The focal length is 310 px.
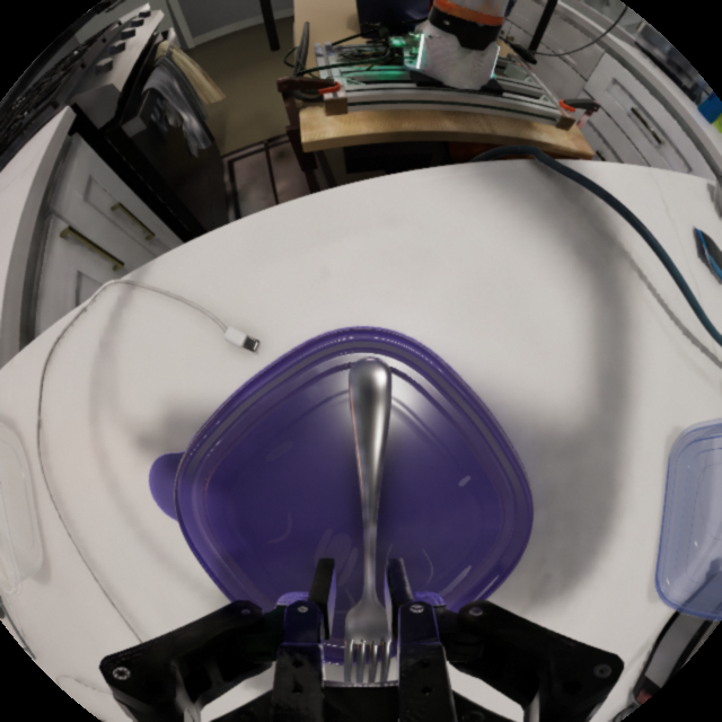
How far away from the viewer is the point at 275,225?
16.0cm

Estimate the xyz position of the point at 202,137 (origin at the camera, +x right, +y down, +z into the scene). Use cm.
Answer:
(-43.7, -61.7, 60.5)

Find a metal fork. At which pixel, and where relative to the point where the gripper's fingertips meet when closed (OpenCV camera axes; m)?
(363, 628), offset (0.002, 0.042, 0.000)

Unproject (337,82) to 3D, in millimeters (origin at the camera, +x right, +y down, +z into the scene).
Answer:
(-39, -466, 363)

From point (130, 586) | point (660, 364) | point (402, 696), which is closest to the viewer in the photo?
point (402, 696)

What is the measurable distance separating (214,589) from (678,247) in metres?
0.458

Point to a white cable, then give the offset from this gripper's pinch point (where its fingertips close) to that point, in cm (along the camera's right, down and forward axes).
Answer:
(243, 337), offset (-5.8, -11.1, 2.5)

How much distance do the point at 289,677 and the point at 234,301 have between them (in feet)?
0.529

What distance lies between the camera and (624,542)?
12.9 centimetres

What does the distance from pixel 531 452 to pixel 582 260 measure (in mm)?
129

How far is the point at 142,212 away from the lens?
0.546 metres

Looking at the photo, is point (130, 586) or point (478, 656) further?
point (130, 586)

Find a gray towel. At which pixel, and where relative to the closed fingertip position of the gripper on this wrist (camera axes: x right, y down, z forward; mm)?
[166, 82], offset (-464, -763, 285)

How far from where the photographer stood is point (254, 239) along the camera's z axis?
0.159 meters

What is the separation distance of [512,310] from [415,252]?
0.062 m

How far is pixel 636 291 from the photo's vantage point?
0.509ft

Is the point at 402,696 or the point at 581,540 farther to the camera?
the point at 581,540

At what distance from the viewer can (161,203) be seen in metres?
0.612

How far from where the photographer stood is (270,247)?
6.21 inches

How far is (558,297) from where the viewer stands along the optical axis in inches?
6.04
